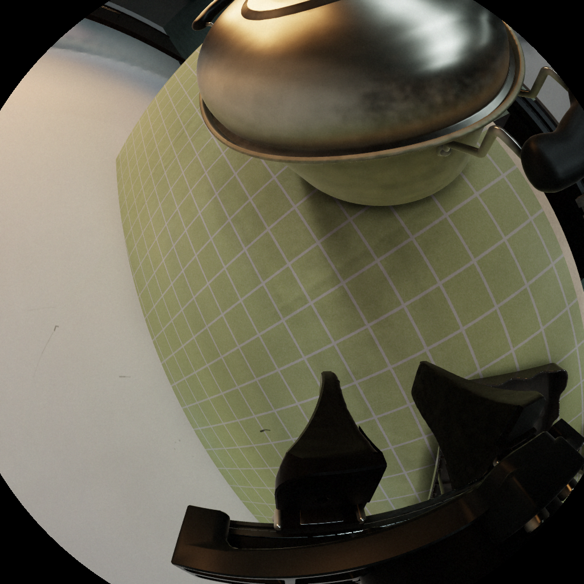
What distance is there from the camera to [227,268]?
0.290m

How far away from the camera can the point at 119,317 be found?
364 millimetres

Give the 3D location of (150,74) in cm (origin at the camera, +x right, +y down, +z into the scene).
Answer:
(-88.3, -135.3, 83.5)

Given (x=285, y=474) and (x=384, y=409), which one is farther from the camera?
(x=384, y=409)

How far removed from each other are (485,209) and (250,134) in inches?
7.91

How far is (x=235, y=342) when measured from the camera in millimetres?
295

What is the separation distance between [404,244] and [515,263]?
0.368 ft

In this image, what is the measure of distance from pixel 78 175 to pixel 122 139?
27.3 cm

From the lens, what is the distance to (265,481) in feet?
1.000

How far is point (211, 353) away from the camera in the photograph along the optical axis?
32.0cm

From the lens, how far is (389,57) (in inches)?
1.89

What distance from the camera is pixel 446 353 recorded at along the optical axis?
18.2 centimetres

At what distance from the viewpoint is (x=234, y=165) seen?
0.897 feet

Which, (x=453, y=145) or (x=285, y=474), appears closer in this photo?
(x=285, y=474)

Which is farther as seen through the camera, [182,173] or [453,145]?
[182,173]

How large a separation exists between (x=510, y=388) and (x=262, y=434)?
312 mm

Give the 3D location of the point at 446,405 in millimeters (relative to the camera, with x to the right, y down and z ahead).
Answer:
(69, 51, 82)
